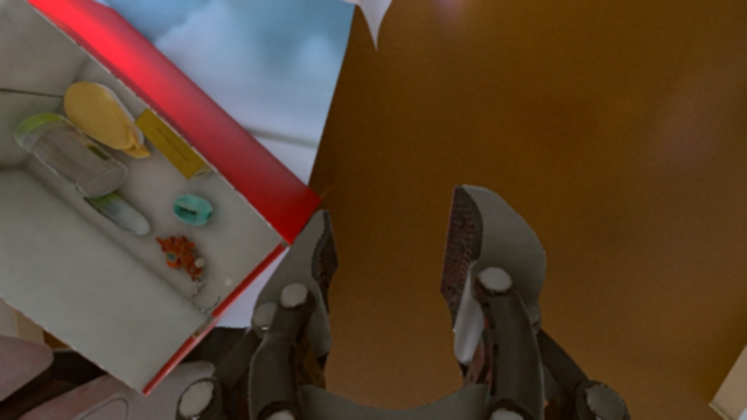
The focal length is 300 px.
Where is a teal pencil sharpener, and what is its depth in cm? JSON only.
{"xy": [188, 212], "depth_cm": 31.2}
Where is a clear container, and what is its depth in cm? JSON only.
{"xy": [88, 177], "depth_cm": 27.7}
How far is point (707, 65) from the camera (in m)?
0.900
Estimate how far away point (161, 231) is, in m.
0.333
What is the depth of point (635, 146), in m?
0.971
